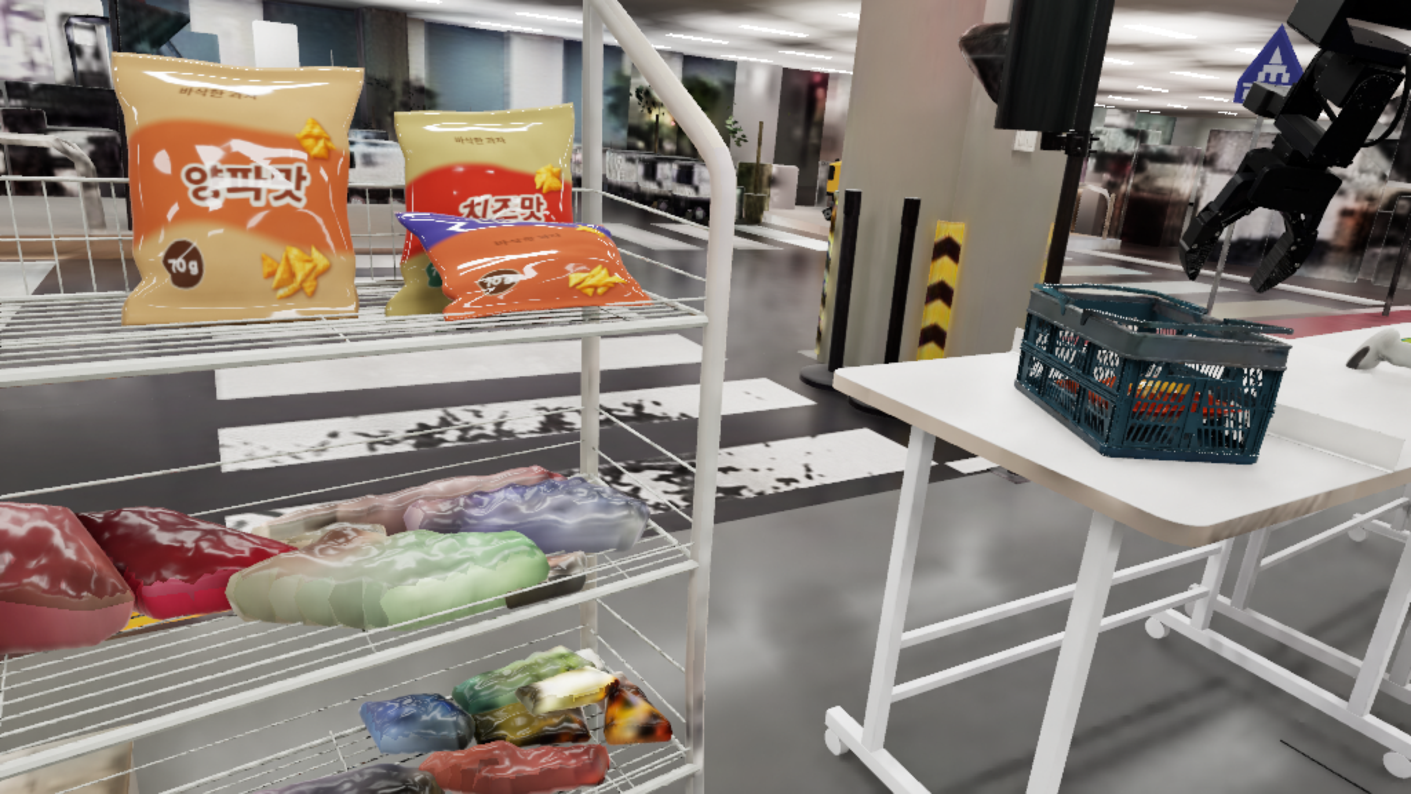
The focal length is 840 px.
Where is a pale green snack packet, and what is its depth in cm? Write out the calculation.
Position in the image: (397, 589)
Edge pixels: (231, 575), (540, 582)
Size in pixels = sqrt((540 - 231)**2 + (582 - 575)**2) = 309 px
True size ~ 26.1 cm
Distance from the camera = focal length * true size / size in pixels = 840 * 26.1 / 309 = 71.0 cm
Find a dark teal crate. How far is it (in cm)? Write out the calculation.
Position in the image: (1072, 317)
Edge pixels: (1019, 354), (1275, 400)
Size in pixels = sqrt((1275 - 1019)**2 + (400 - 354)**2) = 260 px
True size ~ 34.4 cm
Distance from the camera = focal length * true size / size in pixels = 840 * 34.4 / 260 = 111.1 cm
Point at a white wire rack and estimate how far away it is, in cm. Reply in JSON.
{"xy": [696, 644], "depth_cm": 90.4}
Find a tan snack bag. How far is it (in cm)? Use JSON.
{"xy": [225, 250], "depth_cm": 68.6}
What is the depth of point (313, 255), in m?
0.728
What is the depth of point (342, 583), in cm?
72.4
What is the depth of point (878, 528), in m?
2.529
